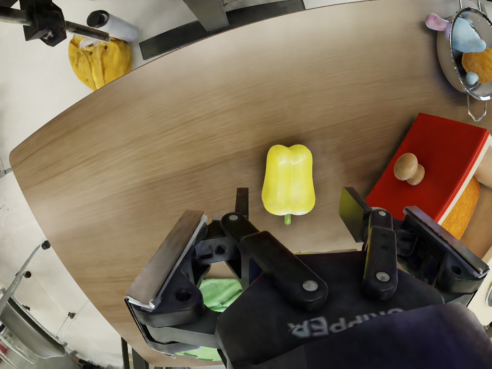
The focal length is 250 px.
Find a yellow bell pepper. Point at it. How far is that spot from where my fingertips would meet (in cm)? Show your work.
Where the fingertips would meet: at (294, 196), depth: about 17.1 cm
Yellow bell pepper: at (293, 166), depth: about 19.2 cm
Forward = object depth - fingertip depth = 19.2 - 17.1 = 2.1 cm
Right of the fingertips: about 0.4 cm
Down from the fingertips: about -2.2 cm
Distance = sqrt(forward^2 + right^2 + down^2) = sqrt(2.1^2 + 0.4^2 + (-2.2)^2) = 3.1 cm
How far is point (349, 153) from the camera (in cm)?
22.5
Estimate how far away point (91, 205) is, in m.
0.251
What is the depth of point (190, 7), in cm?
47.1
